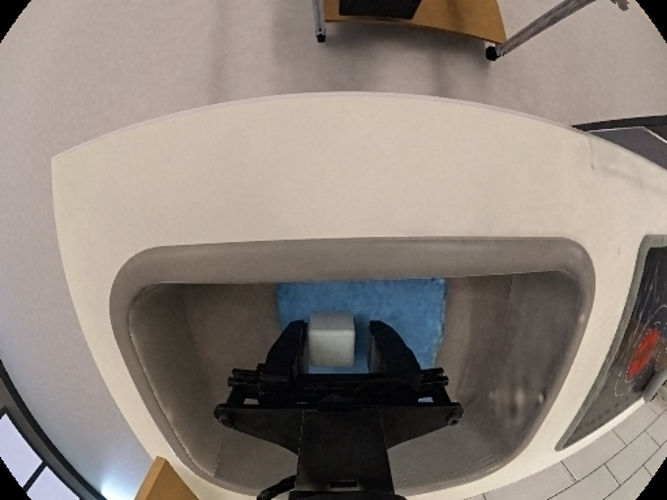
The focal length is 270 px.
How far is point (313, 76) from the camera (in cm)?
53.5
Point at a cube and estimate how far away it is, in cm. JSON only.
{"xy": [339, 327], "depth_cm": 14.0}
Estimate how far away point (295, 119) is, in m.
0.079
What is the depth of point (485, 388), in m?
0.181
